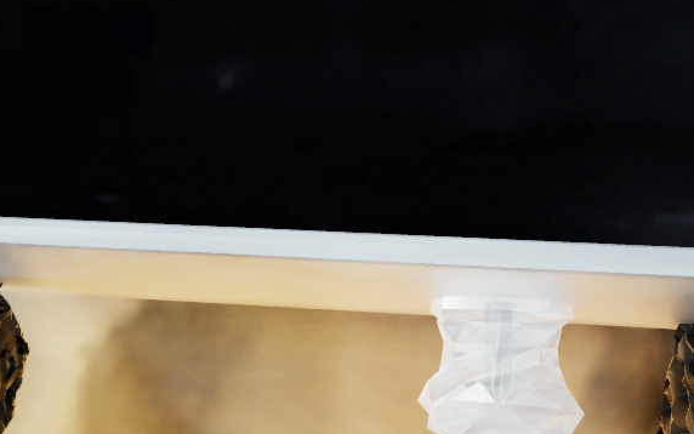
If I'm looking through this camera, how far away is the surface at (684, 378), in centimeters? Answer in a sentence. Seen from the camera, the surface at (684, 378) lies at a depth of 9.2 centimeters.
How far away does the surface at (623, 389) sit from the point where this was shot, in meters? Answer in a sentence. From where the picture was taken, the surface at (623, 389) is about 0.104 meters away.
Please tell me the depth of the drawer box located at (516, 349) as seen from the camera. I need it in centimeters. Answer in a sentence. Measured from the camera, the drawer box located at (516, 349) is 7.3 centimeters away.
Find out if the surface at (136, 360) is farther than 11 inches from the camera No
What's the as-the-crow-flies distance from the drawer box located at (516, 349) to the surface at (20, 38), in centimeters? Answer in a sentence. The segment joining the drawer box located at (516, 349) and the surface at (20, 38) has a length of 7.1 centimeters.
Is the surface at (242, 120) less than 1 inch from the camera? No
